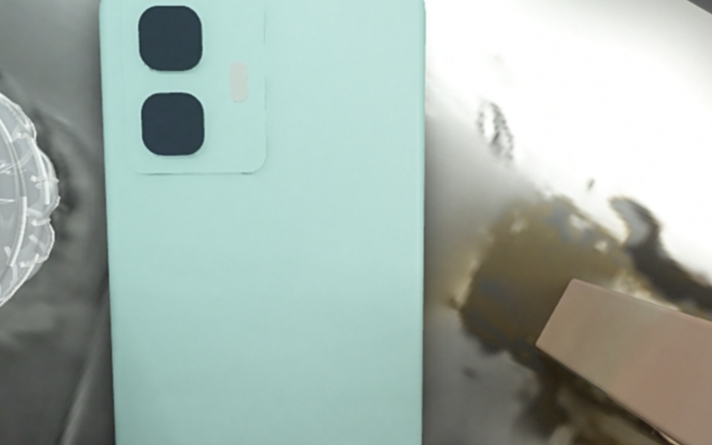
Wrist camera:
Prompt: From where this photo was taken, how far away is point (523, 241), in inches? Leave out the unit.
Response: 5.7

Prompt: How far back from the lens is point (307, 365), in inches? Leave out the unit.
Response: 5.1

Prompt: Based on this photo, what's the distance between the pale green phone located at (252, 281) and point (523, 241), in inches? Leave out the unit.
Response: 2.7

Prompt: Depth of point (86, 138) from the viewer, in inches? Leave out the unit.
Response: 5.3

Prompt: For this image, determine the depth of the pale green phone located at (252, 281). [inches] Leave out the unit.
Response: 5.1

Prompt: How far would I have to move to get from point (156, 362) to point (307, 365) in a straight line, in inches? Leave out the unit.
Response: 1.4

